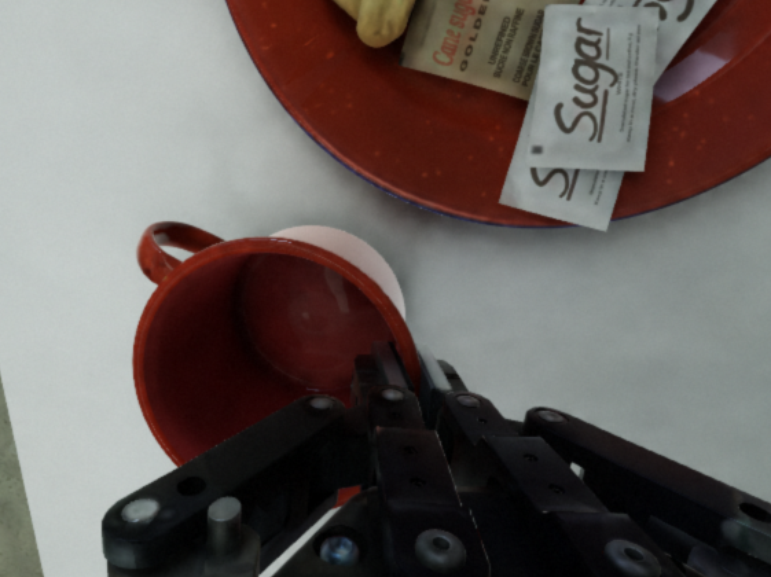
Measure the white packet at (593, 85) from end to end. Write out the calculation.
True span ~ 6.2 cm
Edges: (585, 168), (601, 5)
Span in the image = sqrt((601 - 585)**2 + (168 - 5)**2) = 164 px
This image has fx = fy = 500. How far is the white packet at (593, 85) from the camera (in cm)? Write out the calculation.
Distance = focal length * true span / span in the image = 500 * 6.2 / 164 = 18.9 cm
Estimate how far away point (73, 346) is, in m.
0.27
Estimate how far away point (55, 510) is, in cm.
30.0
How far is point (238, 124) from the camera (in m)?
0.23
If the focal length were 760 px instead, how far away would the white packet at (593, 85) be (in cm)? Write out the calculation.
Distance = focal length * true span / span in the image = 760 * 6.2 / 164 = 28.7 cm
